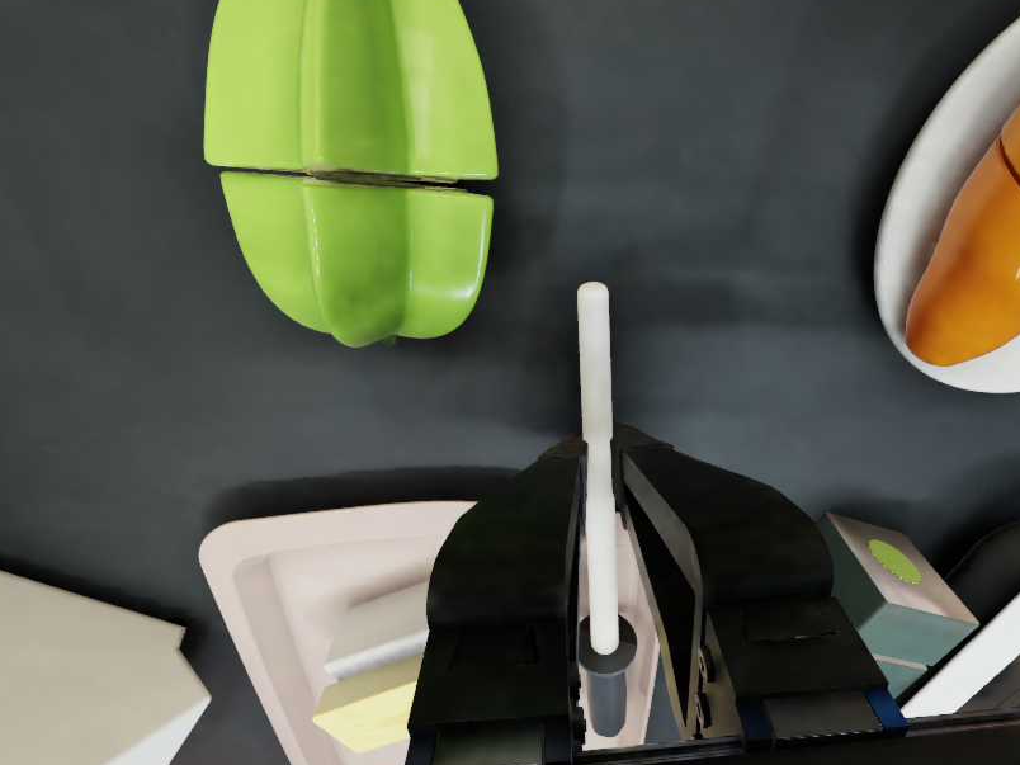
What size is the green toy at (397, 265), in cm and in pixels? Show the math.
True size ≈ 4.5 cm
Opposite edges: (243, 254), (484, 272)
Size in the image = √((484 - 243)² + (272 - 254)²) = 242 px
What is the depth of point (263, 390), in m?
0.14
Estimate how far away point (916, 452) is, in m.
0.16
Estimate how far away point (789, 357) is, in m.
0.14
